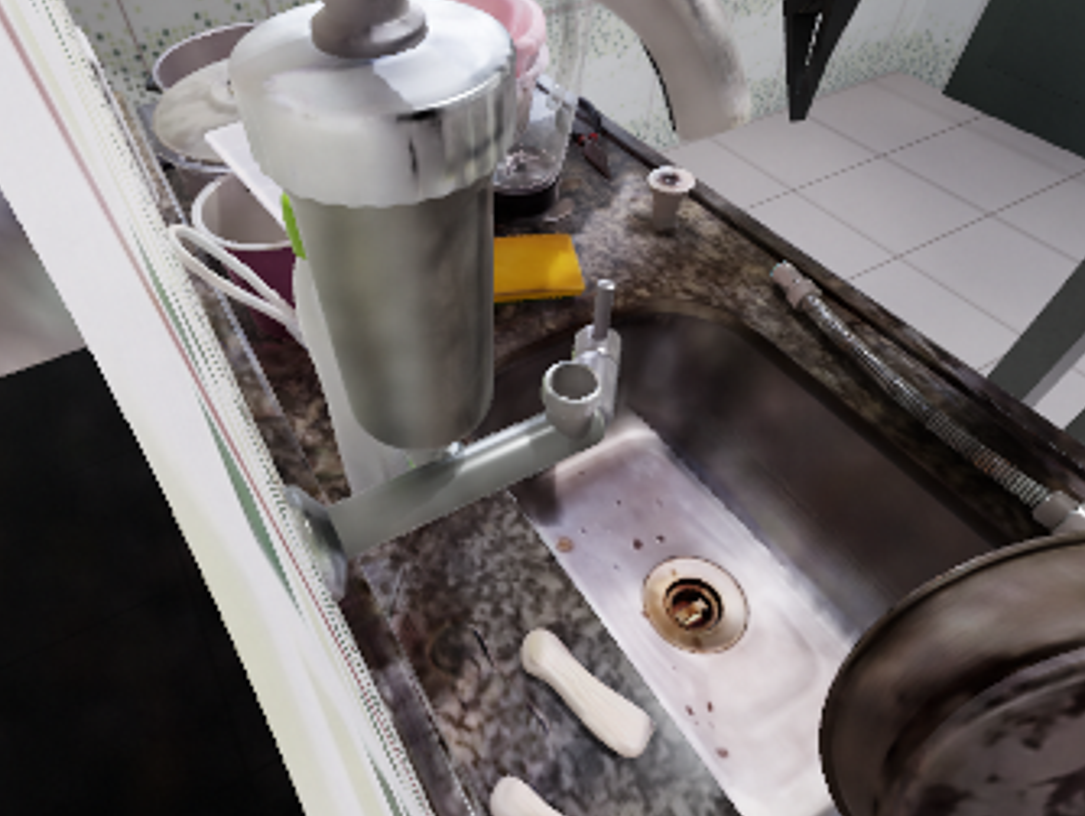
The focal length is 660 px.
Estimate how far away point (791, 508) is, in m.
0.614
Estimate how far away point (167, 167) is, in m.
0.763
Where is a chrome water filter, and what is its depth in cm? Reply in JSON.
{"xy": [384, 190], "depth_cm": 15.0}
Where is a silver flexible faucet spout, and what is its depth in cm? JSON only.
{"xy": [943, 427], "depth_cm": 48.2}
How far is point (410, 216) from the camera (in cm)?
16.1
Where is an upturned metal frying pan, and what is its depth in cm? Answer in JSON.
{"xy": [1067, 814], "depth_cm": 24.3}
